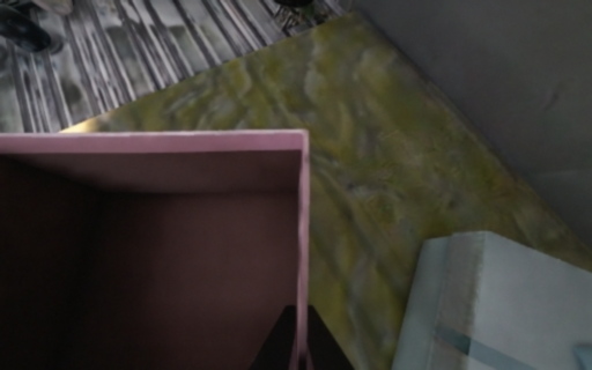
The computer mouse at (12, 24) appears at a camera distance of 10.3 in.
The surface at (293, 212) appears at a camera distance of 5.6 in.
The surface at (234, 348) appears at a camera distance of 4.6 in.
The surface at (348, 110) appears at a camera distance of 10.1 in.
The surface at (232, 301) appears at a camera distance of 4.9 in.
The surface at (318, 287) appears at a camera distance of 7.7 in.
The image puts the surface at (489, 300) at a depth of 5.0 in.
From where the picture was taken, the surface at (118, 123) is about 9.9 in away.
